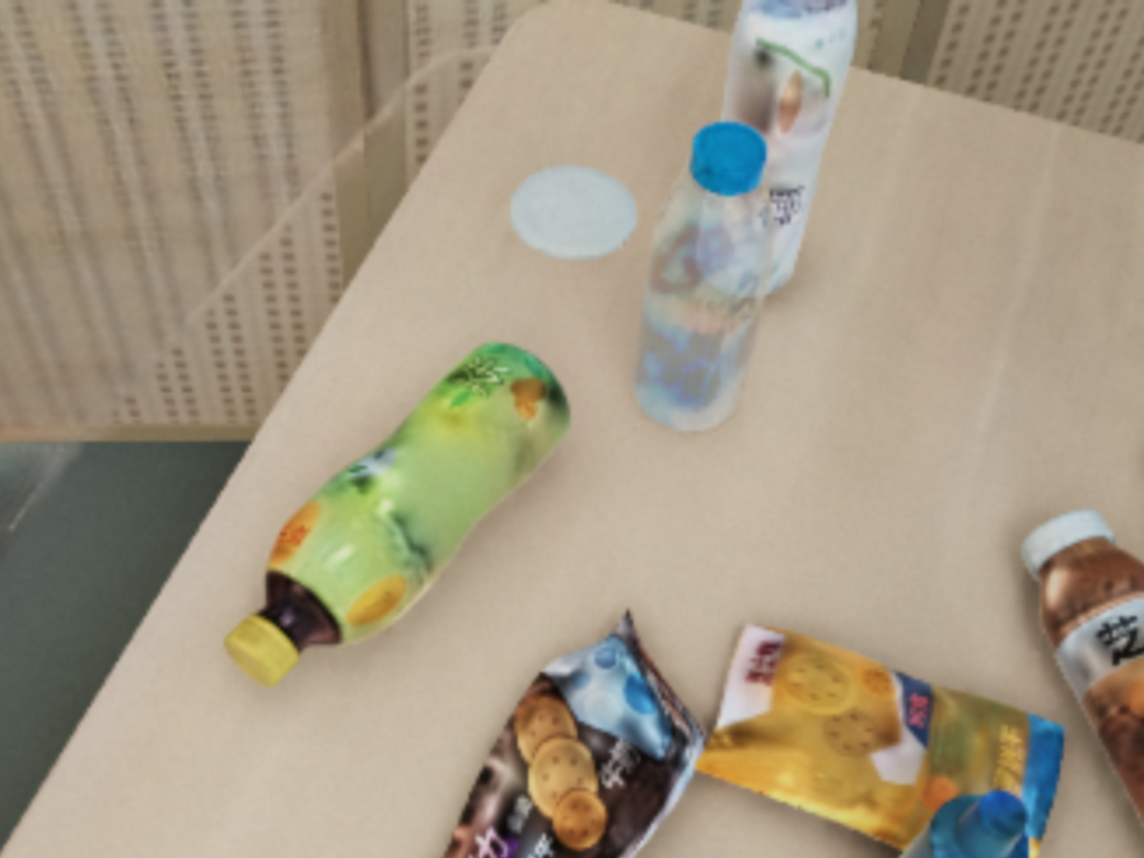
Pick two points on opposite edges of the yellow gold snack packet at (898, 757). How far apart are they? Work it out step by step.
Physical size ≈ 15.4 cm
Edge pixels: (724, 697), (1049, 810)
Size in the image = √((1049 − 724)² + (810 − 697)²) = 344 px
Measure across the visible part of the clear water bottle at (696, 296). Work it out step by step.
Physical size ≈ 5.8 cm
Edge pixels: (644, 287), (761, 309)
Size in the image = √((761 − 644)² + (309 − 287)²) = 119 px
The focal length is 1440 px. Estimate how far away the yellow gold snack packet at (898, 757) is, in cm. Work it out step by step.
Distance from the camera = focal length × physical size / size in the image = 1440 × 15.4 / 344 = 64.5 cm
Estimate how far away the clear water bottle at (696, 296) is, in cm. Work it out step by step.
Distance from the camera = focal length × physical size / size in the image = 1440 × 5.8 / 119 = 70.2 cm
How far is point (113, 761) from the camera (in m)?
0.655
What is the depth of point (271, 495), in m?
0.736
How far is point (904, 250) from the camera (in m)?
0.850
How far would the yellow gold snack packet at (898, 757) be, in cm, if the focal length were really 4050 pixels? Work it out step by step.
Distance from the camera = focal length × physical size / size in the image = 4050 × 15.4 / 344 = 181.3 cm
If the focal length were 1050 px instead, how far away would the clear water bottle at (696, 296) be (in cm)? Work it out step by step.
Distance from the camera = focal length × physical size / size in the image = 1050 × 5.8 / 119 = 51.2 cm
